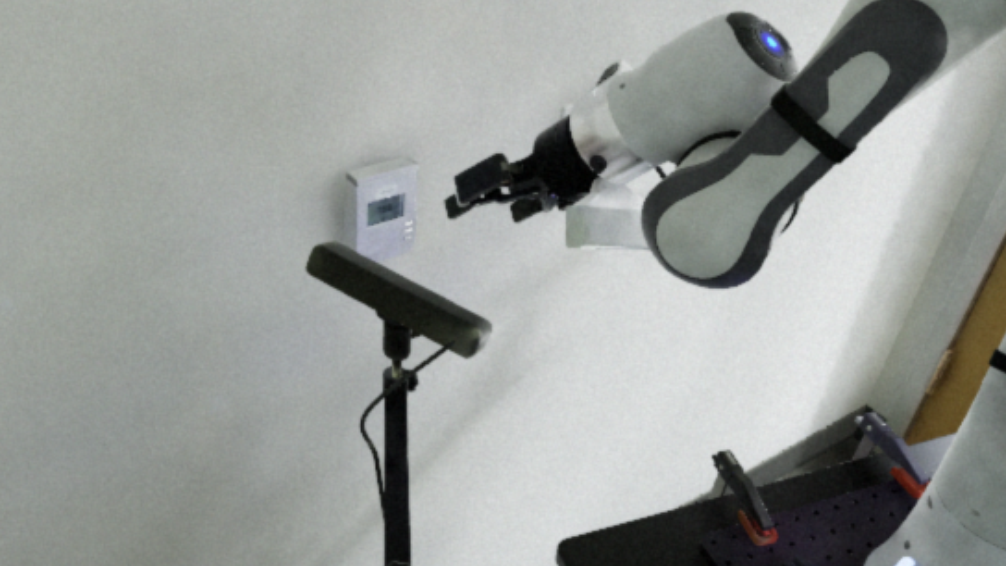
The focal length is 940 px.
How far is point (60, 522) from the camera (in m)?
1.06
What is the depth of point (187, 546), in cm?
119.9
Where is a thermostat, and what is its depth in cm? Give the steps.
Location: (376, 208)
Edge pixels: (343, 209), (417, 209)
Apparent span = 417 - 343 = 74 px
True span ~ 8.6 cm
Depth = focal length * true span / apparent span = 940 * 8.6 / 74 = 109.2 cm
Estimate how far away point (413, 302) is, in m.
0.79
